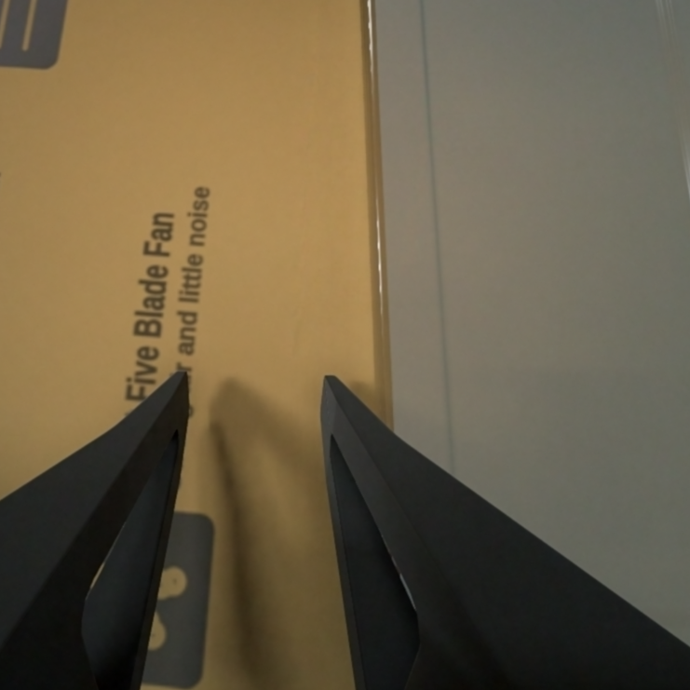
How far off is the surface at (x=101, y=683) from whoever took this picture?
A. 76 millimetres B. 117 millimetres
A
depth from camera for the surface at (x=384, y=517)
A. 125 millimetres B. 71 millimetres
B
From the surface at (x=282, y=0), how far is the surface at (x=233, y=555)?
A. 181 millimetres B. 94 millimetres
A
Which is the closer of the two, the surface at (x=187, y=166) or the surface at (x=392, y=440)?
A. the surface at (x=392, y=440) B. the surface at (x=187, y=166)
A
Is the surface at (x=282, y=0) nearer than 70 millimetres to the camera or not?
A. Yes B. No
B
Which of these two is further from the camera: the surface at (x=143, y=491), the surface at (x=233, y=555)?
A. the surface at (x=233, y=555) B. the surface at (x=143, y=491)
A
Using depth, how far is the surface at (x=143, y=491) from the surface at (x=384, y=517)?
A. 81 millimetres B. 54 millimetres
B
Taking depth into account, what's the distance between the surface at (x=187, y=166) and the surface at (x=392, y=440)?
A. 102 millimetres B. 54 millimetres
A
